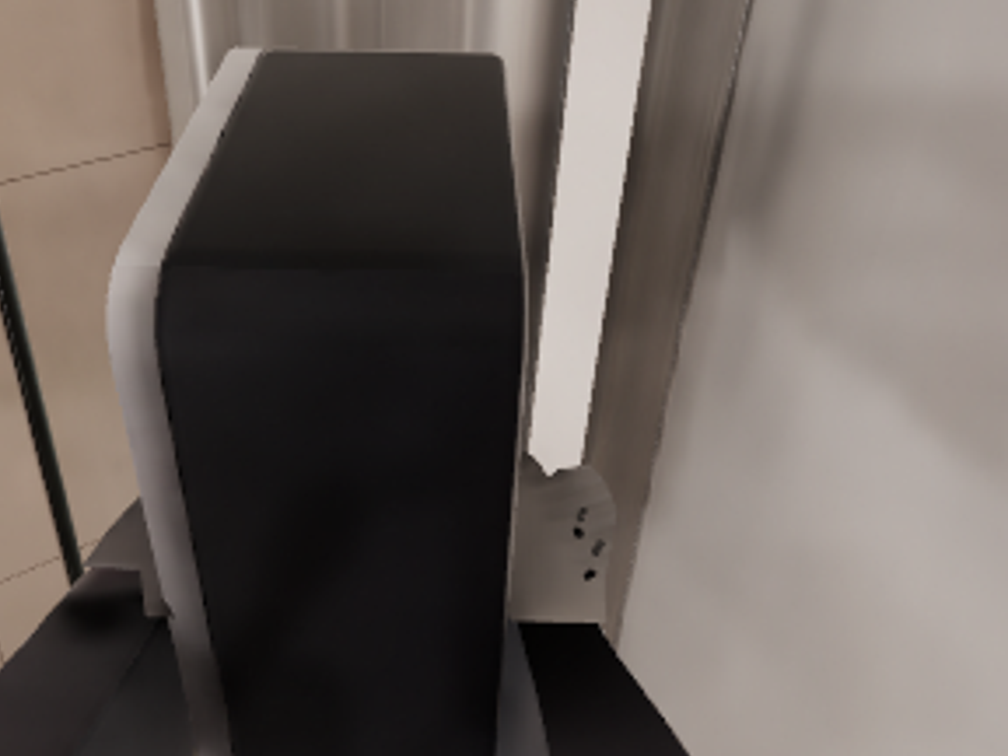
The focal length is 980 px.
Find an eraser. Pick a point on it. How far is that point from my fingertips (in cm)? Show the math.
Where the fingertips would meet: pixel (360, 517), depth ≈ 10.6 cm
Eraser: pixel (306, 589), depth ≈ 7.9 cm
Ahead = object depth − fingertip depth = 7.9 − 10.6 = -2.7 cm
Right of the fingertips ≈ -0.2 cm
Down from the fingertips ≈ -0.1 cm
Straight-line distance = √(ahead² + right² + down²) = √((-2.7)² + (-0.2)² + (-0.1)²) = 2.7 cm
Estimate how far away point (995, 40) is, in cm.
11.5
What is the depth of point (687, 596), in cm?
19.6
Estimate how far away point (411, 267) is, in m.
0.066
